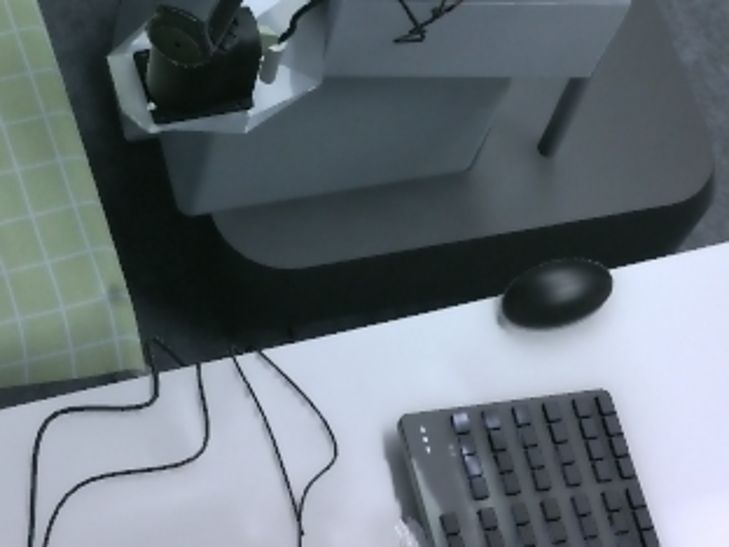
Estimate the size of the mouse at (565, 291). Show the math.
True size ≈ 10.5 cm
Opposite edges: (500, 313), (611, 276)
Size in the image = √((611 - 500)² + (313 - 276)²) = 117 px
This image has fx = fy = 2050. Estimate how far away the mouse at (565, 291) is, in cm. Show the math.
Distance from the camera = focal length × true size / size in the image = 2050 × 10.5 / 117 = 184.0 cm
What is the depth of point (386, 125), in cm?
233.1
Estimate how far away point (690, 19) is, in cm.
291.6
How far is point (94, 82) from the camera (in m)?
2.729
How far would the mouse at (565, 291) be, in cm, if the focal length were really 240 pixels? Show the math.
Distance from the camera = focal length × true size / size in the image = 240 × 10.5 / 117 = 21.5 cm
